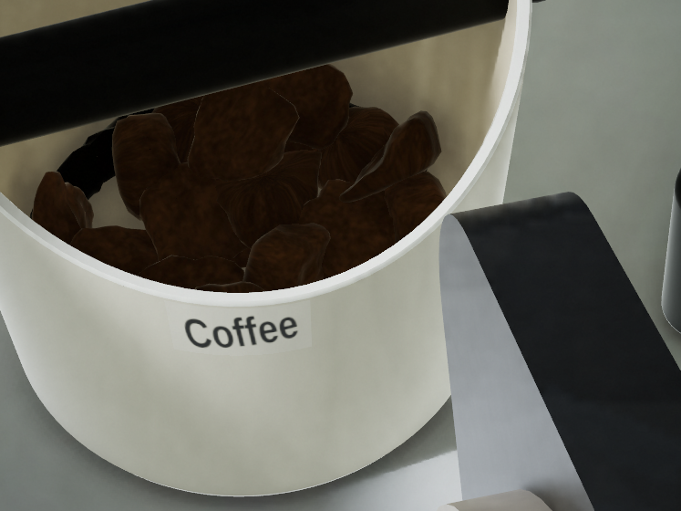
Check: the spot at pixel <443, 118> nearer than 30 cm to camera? Nope
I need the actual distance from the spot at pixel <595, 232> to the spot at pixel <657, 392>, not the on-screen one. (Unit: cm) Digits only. 3.4
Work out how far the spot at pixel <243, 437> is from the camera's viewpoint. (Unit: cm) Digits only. 63.0
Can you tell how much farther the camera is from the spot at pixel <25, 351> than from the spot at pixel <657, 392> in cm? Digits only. 38.7
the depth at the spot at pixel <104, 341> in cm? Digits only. 60.1
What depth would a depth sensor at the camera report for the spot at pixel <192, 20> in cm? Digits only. 60.1
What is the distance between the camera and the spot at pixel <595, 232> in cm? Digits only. 29.1
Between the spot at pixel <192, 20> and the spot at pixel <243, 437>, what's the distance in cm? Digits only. 10.6
